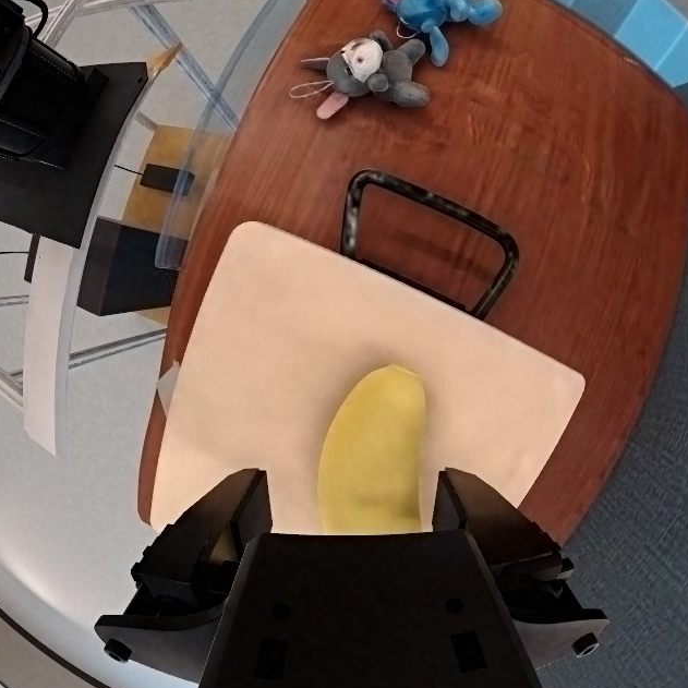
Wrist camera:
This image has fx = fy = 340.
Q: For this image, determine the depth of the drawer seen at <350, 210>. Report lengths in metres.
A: I'd say 0.161 metres.
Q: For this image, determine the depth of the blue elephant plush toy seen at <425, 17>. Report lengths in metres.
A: I'd say 0.154 metres.
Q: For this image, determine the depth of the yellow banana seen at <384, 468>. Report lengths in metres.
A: I'd say 0.090 metres.
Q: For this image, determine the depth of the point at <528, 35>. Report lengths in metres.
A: I'd say 0.172 metres.
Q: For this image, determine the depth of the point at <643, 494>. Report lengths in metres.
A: I'd say 0.187 metres.
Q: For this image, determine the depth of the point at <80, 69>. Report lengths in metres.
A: I'd say 0.149 metres.
